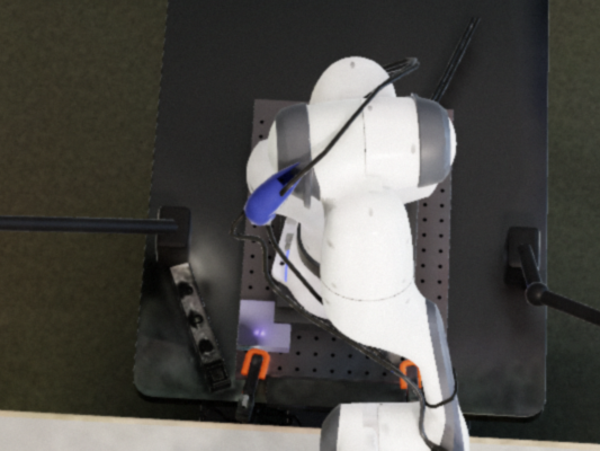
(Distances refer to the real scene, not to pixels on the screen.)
pixel (163, 80) / pixel (352, 164) distance = 0.94 metres
farther of pixel (441, 352) and pixel (75, 36) = Pixel (75, 36)
distance from camera to pixel (163, 80) = 3.60 metres
pixel (75, 36) / pixel (320, 185) distance = 1.85 metres
line length pixel (357, 43) to pixel (185, 114) = 0.29 metres
pixel (185, 114) depth value = 3.57 metres
